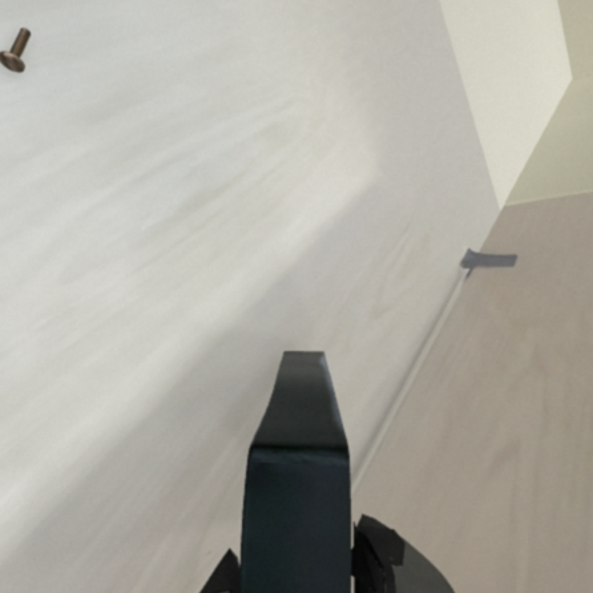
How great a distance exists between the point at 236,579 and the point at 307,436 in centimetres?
5.1

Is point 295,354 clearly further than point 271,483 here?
Yes

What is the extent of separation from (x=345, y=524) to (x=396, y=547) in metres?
0.017

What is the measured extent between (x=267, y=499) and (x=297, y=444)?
0.72 inches

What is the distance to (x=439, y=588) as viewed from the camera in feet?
0.377

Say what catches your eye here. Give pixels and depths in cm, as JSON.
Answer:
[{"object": "metal screw", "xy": [5, 57], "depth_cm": 16.1}, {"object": "black tray", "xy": [317, 493], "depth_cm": 12.5}]

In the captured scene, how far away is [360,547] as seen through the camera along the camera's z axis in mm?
130

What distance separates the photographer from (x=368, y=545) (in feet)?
0.424

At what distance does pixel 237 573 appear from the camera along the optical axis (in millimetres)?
135

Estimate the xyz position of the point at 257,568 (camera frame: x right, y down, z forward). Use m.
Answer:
(-0.013, 0.084, 0.126)

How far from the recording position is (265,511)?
0.413 feet

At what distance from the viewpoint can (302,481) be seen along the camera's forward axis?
0.409 ft

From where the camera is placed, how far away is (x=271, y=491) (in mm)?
126

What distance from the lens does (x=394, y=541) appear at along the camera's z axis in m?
0.128

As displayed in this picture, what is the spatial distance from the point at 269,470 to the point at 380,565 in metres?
0.041

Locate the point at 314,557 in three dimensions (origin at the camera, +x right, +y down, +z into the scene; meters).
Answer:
(0.005, 0.079, 0.125)

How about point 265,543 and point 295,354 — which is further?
point 295,354
